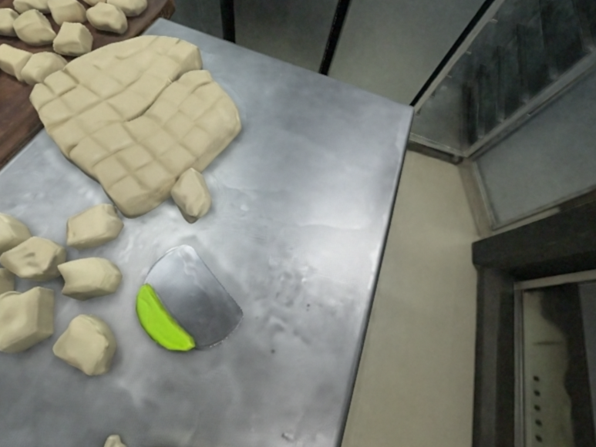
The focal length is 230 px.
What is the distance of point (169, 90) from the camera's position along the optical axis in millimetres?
425

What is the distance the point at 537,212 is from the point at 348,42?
126.4 cm

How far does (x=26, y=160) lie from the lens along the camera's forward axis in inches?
13.67

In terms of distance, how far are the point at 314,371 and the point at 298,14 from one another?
59.07 inches

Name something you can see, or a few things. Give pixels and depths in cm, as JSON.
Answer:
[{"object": "dough scraper", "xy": [207, 318], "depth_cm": 31.3}, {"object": "large scored cream dough slab", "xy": [157, 124], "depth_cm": 39.0}]

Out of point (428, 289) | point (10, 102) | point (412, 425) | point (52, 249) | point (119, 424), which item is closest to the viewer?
point (119, 424)

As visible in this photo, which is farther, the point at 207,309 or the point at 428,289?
the point at 428,289

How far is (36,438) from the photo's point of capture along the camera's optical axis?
221 mm

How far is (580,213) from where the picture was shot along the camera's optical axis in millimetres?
1104

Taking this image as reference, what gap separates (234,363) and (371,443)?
1096 millimetres

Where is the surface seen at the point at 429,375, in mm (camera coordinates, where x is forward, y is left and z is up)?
(1165, -602, -740)

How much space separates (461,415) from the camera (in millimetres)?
1125

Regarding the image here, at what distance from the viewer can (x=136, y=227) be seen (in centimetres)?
34.5

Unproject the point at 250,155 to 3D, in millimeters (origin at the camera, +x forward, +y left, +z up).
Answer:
(449, 103, 131)

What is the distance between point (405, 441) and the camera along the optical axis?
3.373ft

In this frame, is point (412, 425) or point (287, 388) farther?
point (412, 425)

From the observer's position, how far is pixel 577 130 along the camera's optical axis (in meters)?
1.211

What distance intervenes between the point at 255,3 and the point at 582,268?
78.40 inches
